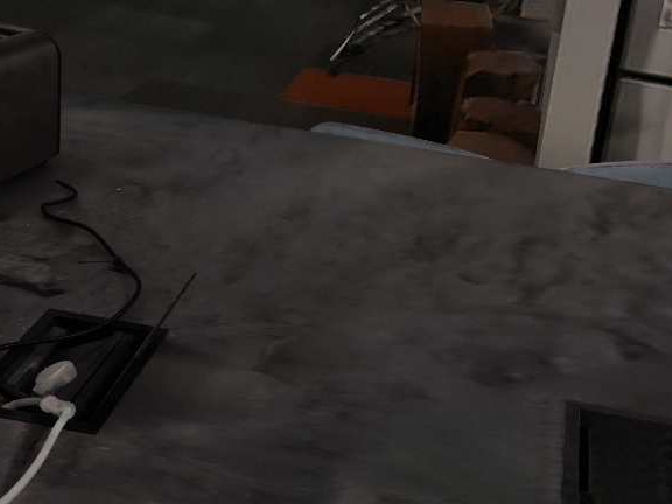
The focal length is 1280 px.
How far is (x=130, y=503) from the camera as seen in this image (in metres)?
1.08

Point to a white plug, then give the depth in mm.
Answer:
(62, 369), 1279 mm

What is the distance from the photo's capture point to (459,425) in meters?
1.26

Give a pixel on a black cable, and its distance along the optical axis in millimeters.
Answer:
(9, 397), 1208 millimeters

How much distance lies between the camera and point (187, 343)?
1.36 metres

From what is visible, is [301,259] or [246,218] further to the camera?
[246,218]

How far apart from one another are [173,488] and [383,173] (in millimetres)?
920

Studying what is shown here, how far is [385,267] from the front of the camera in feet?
5.26

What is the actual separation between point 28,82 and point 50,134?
10.4 centimetres

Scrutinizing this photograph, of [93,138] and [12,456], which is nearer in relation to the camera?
[12,456]

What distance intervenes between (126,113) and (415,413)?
0.99 m

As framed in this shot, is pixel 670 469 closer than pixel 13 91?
Yes

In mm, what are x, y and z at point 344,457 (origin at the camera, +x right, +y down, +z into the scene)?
(8, 190, 1180)

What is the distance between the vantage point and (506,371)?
1.38 m

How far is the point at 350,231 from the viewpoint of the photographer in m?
1.71

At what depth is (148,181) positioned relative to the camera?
5.914ft

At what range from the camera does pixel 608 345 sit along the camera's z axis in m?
1.46

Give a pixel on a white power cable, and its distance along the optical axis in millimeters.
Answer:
(63, 412), 1142 millimeters

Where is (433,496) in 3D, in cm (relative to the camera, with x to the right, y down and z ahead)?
(8.7, 21.8, 113.6)

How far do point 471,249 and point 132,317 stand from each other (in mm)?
503
